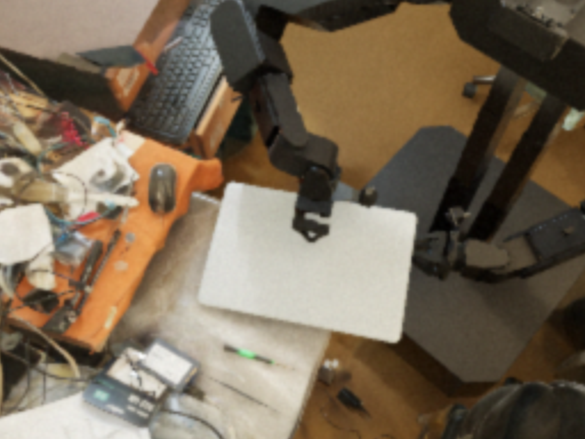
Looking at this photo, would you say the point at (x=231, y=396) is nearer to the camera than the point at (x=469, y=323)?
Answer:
Yes.
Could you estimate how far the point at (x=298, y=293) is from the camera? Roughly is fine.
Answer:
1.2 metres.
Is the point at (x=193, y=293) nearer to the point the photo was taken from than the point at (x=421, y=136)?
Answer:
Yes.
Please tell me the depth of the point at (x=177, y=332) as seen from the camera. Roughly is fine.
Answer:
1.2 metres.
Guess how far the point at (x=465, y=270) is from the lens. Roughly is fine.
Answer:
1.3 metres.
